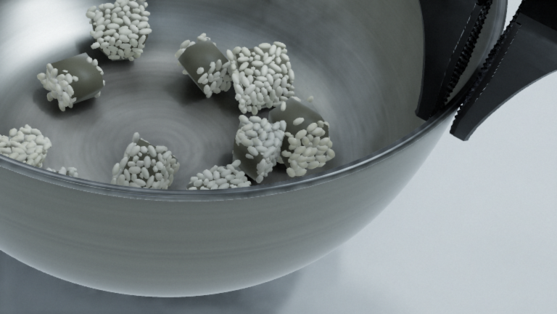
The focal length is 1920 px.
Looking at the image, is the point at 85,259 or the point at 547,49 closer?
the point at 547,49

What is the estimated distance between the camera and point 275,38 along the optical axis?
0.712 meters

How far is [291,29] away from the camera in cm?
71.1

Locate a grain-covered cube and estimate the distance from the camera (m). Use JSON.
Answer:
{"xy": [270, 72], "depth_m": 0.686}

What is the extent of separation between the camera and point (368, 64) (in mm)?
692

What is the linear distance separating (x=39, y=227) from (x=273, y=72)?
0.147 m

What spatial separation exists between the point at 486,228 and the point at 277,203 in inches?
6.63

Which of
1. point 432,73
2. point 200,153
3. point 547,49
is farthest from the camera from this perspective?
point 200,153

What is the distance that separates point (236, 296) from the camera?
0.668 meters

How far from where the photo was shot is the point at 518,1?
79.5 cm

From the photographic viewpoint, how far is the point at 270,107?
691 mm

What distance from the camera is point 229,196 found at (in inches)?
21.19

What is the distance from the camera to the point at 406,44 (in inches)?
26.70

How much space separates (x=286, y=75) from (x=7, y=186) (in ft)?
0.529

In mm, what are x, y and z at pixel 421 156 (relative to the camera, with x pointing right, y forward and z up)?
(44, 590, 0)

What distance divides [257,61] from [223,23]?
37 mm

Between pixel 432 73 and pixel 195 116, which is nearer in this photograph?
pixel 432 73

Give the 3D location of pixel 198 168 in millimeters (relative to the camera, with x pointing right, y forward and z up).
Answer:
(-28, 669, -4)
